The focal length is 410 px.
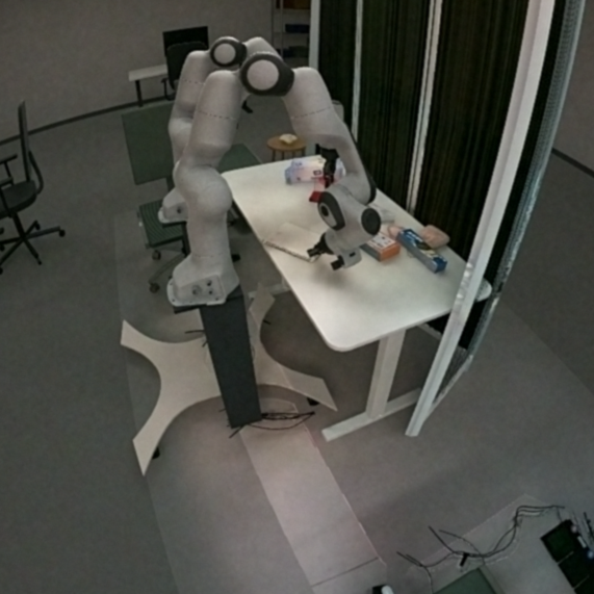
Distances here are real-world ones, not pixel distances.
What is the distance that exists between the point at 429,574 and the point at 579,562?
0.634 meters

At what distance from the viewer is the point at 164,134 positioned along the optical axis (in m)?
2.074

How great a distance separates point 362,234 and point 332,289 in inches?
9.81

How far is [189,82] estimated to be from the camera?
3.990ft

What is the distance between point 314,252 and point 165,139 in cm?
140.1

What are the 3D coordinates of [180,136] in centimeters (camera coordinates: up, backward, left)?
(53.8, -126.4, 39.6)

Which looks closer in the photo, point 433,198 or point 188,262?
point 188,262

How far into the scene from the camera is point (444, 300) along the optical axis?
1.174 m

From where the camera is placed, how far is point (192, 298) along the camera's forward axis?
1.169 m

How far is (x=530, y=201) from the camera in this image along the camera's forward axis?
1.193 m

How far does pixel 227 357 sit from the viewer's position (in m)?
1.357

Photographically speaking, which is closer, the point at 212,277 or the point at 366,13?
the point at 212,277

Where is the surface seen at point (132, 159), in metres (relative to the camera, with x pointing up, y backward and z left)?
(0.767, -2.075, 0.927)

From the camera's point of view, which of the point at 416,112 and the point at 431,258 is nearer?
the point at 431,258

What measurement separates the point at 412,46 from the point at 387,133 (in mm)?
430

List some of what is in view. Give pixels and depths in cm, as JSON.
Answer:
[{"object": "long blue box", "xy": [411, 243], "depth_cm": 133.4}, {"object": "black rectangular panel", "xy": [573, 569], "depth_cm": 104.9}]

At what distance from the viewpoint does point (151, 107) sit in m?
1.942

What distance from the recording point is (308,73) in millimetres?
847
